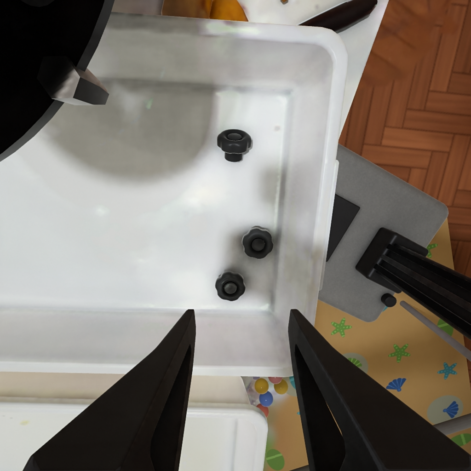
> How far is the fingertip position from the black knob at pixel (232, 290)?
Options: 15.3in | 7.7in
7.7in
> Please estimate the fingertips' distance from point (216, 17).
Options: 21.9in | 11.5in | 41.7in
11.5in
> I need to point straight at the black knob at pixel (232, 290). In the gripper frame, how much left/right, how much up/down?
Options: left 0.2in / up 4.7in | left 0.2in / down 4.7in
left 0.2in / down 4.7in
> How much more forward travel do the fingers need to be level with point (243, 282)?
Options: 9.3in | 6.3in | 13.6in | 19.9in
6.3in
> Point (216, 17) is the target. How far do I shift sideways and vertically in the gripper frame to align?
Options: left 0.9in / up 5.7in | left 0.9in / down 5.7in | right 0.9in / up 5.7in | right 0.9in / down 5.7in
left 0.9in / up 5.7in
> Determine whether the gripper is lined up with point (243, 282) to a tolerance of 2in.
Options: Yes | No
No
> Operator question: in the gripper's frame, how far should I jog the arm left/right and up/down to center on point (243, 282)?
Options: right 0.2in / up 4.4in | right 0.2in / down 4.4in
right 0.2in / down 4.4in
